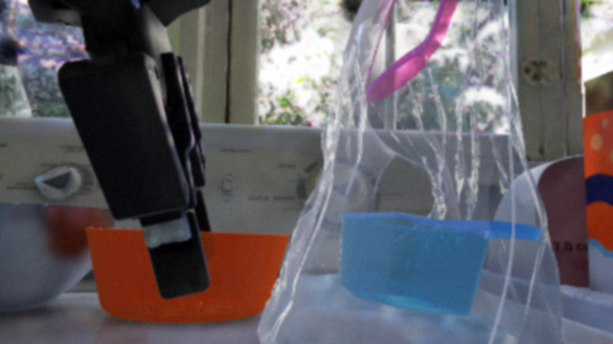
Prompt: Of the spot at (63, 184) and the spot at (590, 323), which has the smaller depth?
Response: the spot at (590, 323)

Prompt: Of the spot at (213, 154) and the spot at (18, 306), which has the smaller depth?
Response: the spot at (18, 306)

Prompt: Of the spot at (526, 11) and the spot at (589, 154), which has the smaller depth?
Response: the spot at (589, 154)

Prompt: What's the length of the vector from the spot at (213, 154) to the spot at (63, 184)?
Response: 151 millimeters

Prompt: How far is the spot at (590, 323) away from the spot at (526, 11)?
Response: 685 millimeters

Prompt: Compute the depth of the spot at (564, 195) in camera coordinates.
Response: 543 millimeters

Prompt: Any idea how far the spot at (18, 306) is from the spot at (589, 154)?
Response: 508 millimeters

